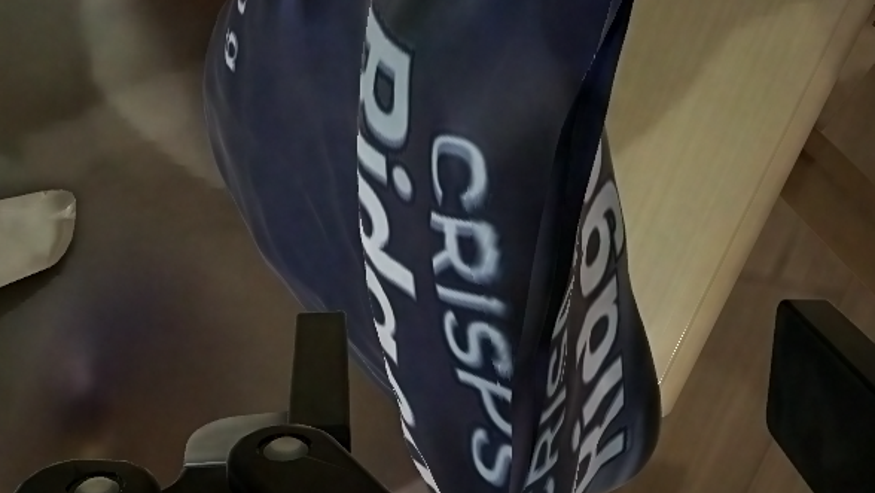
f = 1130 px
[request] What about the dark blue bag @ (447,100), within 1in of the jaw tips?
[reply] no
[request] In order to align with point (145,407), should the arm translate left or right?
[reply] left
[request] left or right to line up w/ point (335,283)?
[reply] left
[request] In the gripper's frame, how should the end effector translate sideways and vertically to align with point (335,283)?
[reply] left 1.3in and down 2.4in
